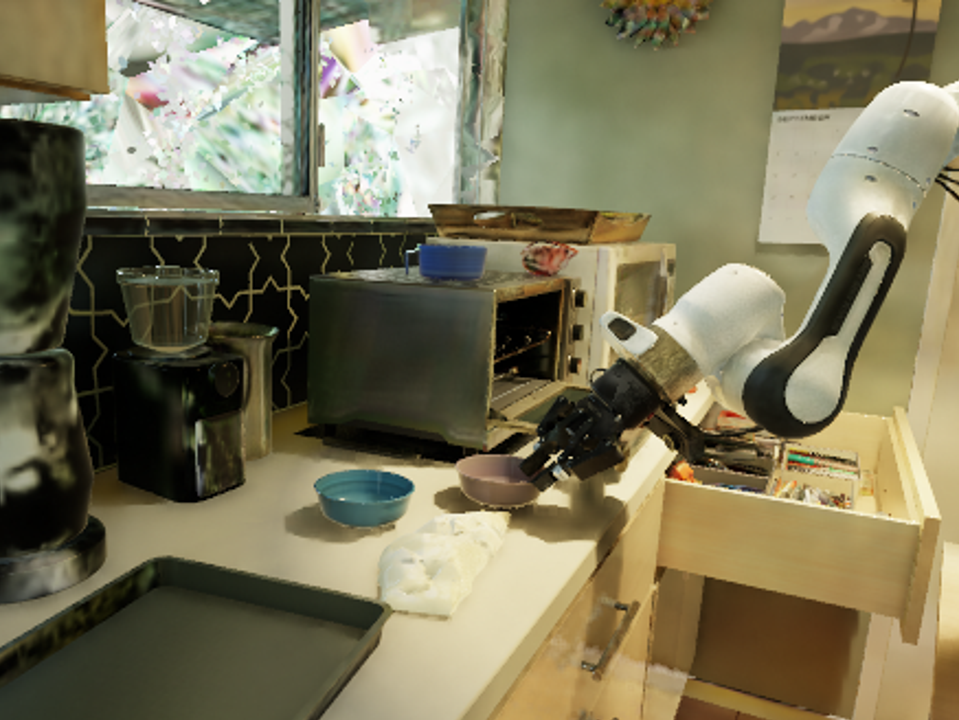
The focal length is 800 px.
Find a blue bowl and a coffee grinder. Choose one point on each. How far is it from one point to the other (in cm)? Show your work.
Blue bowl: at (385, 508), depth ~ 89.0 cm
Coffee grinder: at (156, 389), depth ~ 95.8 cm
Difference in the image plane ~ 30.4 cm
Depth difference = 95.8 - 89.0 = 6.8 cm
Distance = sqrt(difference in the image plane**2 + depth difference**2) = sqrt(30.4**2 + 6.8**2) = 31.2 cm
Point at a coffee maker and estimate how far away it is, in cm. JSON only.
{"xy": [3, 490], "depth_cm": 70.2}
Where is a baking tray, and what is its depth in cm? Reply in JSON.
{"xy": [77, 705], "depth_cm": 57.5}
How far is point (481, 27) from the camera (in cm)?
216.0
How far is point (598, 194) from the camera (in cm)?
210.0
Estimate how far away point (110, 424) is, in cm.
108.6
